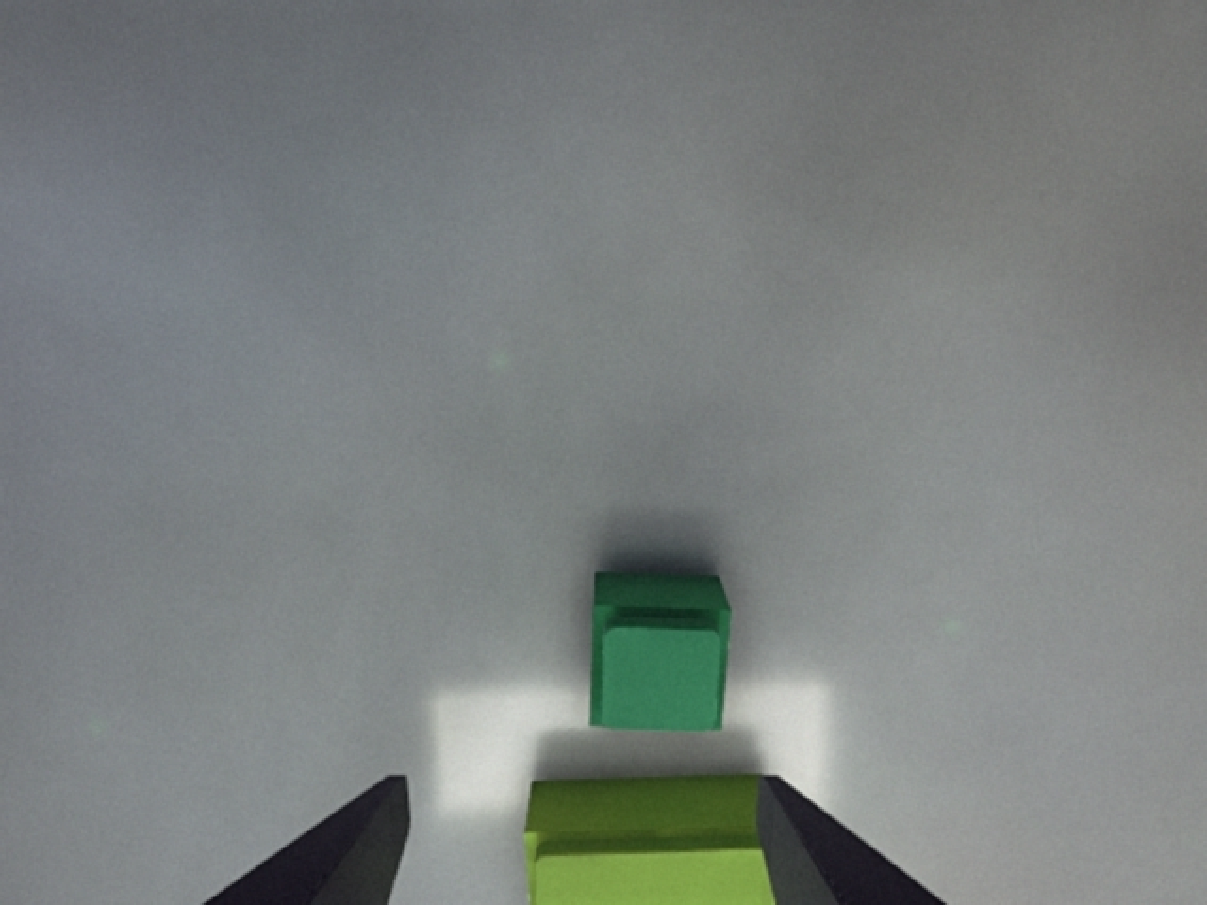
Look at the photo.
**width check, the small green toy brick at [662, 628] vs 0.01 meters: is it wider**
Yes

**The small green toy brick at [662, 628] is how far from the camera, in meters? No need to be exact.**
Around 0.17 meters

